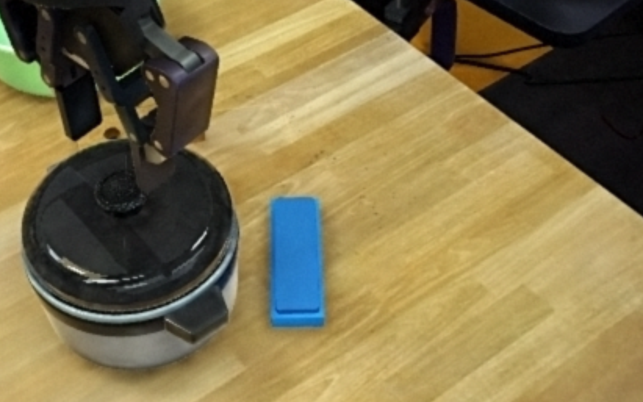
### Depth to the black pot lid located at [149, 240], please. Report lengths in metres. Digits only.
0.507

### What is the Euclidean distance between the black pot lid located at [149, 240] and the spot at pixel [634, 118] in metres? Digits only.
1.483

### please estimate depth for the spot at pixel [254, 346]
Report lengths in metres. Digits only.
0.555

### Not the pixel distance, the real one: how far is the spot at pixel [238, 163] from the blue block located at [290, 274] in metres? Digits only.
0.116

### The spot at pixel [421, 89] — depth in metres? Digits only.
0.710

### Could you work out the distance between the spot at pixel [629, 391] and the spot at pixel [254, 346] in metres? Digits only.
0.215

